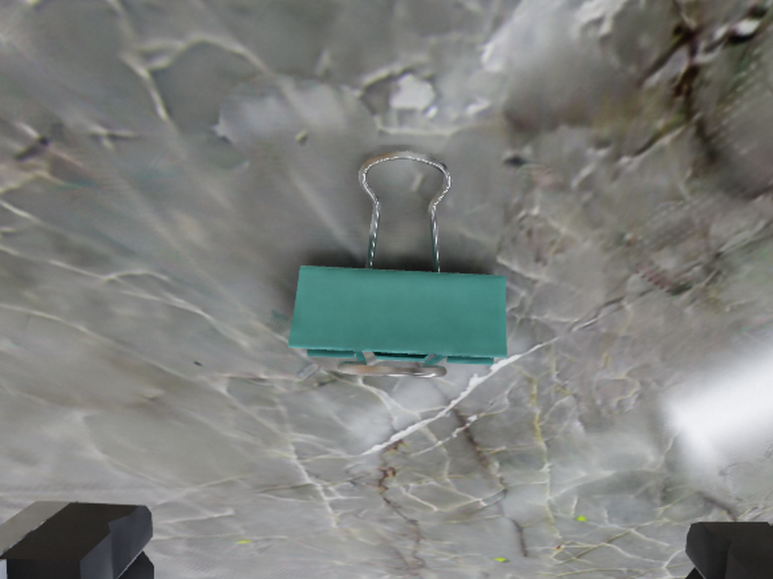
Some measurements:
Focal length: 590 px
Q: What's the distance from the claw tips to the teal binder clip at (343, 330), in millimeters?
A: 58 mm
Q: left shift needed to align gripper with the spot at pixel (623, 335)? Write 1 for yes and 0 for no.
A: 0
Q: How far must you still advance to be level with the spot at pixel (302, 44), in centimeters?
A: 3 cm
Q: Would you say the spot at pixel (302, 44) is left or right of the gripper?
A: Left
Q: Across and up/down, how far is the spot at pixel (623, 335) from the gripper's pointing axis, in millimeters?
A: 54 mm to the right / 20 mm up
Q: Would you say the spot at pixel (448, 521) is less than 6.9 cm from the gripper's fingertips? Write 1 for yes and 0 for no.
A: 0
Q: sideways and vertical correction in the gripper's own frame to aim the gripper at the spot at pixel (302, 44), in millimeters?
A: 22 mm to the left / 82 mm up
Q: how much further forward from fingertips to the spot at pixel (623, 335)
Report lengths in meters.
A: 0.07 m
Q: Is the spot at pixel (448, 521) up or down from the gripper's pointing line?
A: Down
